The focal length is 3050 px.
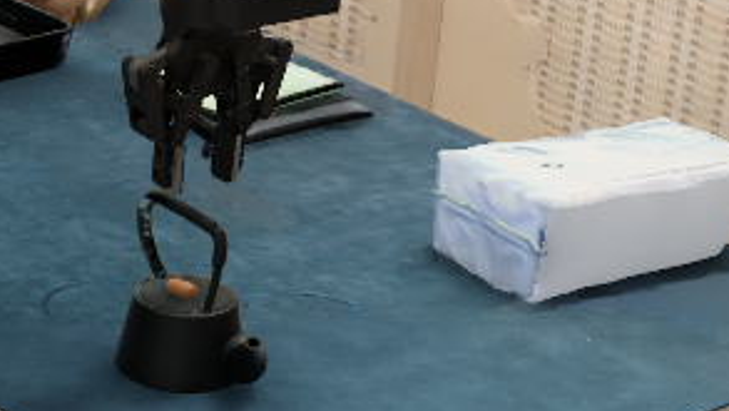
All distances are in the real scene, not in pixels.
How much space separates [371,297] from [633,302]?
207mm

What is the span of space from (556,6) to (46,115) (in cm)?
70.9

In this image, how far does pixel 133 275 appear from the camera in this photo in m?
2.316

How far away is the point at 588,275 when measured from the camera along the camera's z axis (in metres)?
2.376

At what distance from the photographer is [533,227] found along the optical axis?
2.329 metres

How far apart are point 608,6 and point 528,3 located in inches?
4.57

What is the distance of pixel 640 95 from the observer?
3.050 metres

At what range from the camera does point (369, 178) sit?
255.2cm

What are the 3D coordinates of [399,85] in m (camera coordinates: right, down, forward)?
(0.038, -0.130, 3.321)

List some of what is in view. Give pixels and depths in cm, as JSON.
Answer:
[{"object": "black kettle", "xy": [195, 359], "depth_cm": 213.2}, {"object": "white tissue pack", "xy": [526, 200], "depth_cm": 232.9}]

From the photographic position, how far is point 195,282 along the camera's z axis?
2.177 metres

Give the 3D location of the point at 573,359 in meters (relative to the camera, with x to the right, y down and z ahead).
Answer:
(0.154, 0.114, 2.260)

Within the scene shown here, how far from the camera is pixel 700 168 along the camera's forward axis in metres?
2.421

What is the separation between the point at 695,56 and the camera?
2983mm
